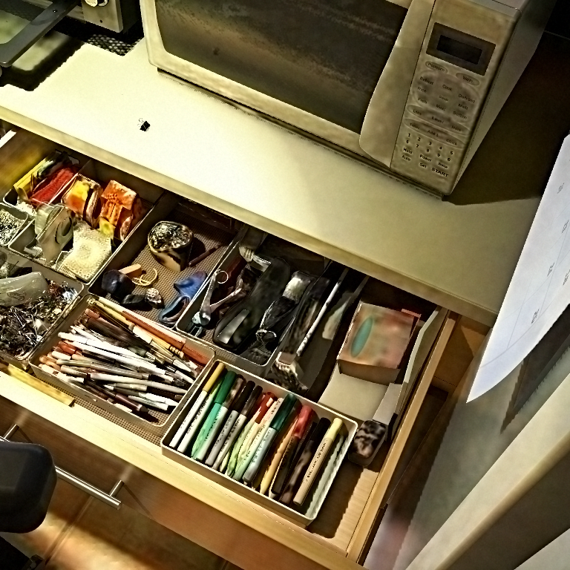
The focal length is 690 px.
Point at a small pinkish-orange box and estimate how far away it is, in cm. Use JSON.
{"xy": [377, 361], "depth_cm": 97.7}
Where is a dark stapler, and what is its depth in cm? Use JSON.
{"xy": [251, 318], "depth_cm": 106.2}
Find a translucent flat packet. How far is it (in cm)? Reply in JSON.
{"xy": [63, 223], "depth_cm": 112.3}
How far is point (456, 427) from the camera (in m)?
0.821
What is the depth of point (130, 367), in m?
0.993
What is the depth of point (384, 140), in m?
0.947
